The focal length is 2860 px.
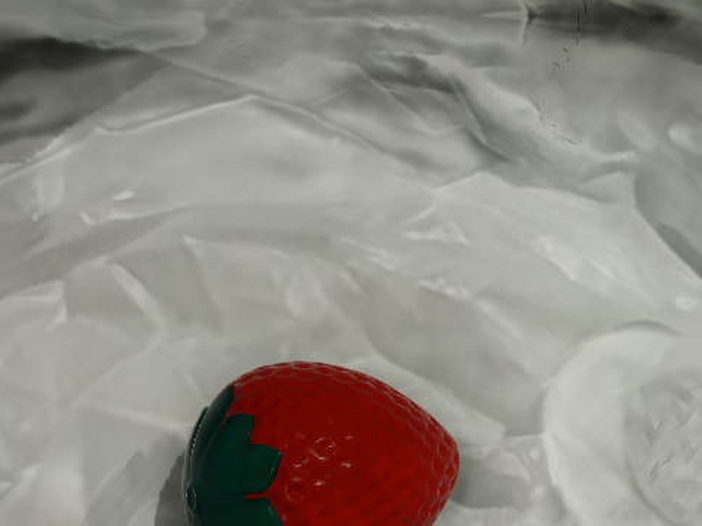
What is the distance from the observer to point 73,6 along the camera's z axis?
21.81 inches

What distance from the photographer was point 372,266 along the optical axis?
548mm

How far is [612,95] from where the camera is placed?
0.559 m

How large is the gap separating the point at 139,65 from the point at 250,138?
2.6 centimetres

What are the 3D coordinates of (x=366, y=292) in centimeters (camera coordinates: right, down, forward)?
(0.3, 0.6, 54.7)

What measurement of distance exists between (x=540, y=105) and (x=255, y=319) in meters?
0.072

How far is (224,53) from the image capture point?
0.569m

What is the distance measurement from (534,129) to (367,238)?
0.044 metres

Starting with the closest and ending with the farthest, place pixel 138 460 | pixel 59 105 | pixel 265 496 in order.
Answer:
pixel 265 496 → pixel 138 460 → pixel 59 105

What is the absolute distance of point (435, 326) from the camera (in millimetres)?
551

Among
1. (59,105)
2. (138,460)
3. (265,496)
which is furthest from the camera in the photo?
(59,105)

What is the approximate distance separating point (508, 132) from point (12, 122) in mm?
99

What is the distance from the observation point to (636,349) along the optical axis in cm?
55.6

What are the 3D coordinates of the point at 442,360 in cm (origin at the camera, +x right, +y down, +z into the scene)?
(1.8, 1.9, 55.3)

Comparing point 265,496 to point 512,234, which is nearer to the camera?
point 265,496

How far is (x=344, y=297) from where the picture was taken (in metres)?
0.547

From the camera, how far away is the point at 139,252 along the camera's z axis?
0.558 m

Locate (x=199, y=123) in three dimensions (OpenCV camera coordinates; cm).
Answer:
(-3.0, -2.8, 57.6)

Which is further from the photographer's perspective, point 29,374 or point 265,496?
point 29,374

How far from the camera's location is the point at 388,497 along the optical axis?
1.661 feet

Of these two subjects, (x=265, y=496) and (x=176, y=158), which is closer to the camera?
(x=265, y=496)

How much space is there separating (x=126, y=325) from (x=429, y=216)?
6.4 centimetres
